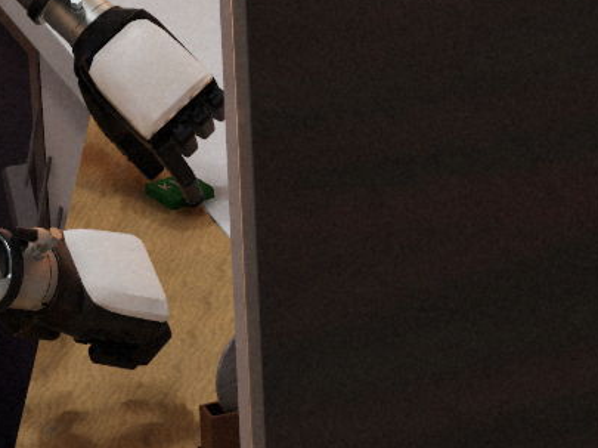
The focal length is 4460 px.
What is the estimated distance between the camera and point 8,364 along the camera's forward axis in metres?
4.782

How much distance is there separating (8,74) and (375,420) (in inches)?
84.47

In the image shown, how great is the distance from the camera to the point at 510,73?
7.902 ft

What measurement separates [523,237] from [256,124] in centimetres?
18.5

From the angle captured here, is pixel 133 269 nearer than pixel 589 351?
No

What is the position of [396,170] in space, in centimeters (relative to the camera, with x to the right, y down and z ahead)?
(5.3, -2.9, 240.2)

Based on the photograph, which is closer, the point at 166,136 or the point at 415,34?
the point at 415,34

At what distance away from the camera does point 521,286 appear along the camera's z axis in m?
2.464

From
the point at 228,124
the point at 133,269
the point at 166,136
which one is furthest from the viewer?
the point at 166,136

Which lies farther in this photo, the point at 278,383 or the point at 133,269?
the point at 133,269

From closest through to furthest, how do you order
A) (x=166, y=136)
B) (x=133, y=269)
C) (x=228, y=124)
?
(x=228, y=124) < (x=133, y=269) < (x=166, y=136)

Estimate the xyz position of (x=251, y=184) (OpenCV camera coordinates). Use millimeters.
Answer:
(-25, -21, 2366)

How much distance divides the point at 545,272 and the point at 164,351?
1.220 m

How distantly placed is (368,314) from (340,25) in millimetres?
172

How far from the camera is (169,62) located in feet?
12.584

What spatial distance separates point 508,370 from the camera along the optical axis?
2482mm

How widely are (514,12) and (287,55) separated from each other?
0.134 m

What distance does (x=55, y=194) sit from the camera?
4.466 meters

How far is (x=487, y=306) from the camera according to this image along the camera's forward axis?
8.070 ft

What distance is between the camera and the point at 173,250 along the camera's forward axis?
3835 mm

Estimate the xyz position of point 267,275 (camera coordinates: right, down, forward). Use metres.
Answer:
(-0.017, 0.028, 2.393)

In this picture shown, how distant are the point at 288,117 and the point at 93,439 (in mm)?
1192

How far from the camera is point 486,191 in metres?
2.431
